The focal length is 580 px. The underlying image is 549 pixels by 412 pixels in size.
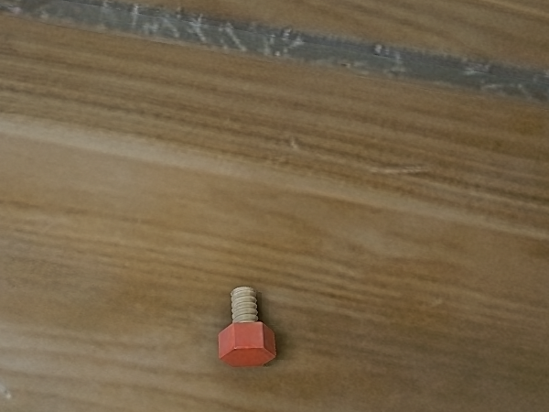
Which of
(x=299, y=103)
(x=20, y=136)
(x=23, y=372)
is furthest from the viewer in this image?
(x=299, y=103)

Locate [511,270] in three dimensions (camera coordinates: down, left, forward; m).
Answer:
(0.033, -0.117, 0.294)

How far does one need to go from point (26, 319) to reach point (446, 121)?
23.9 cm

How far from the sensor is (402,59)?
13.37 inches

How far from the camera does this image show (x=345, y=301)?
0.277 meters

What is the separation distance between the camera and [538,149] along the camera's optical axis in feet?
1.064

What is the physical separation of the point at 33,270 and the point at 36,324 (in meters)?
0.026

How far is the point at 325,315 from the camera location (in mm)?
274

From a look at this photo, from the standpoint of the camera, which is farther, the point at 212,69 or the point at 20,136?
the point at 212,69

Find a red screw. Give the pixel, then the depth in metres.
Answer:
[234, 351], 0.240 metres

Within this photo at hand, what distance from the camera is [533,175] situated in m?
0.317

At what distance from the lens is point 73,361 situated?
25.2 centimetres

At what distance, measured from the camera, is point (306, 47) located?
33.6 cm

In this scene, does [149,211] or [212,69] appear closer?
[149,211]

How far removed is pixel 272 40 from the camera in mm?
335

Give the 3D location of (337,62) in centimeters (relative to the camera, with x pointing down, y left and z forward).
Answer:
(-8.0, -3.5, 33.4)

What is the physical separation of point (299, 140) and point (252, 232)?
0.059m

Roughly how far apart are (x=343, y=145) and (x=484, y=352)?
12.5cm
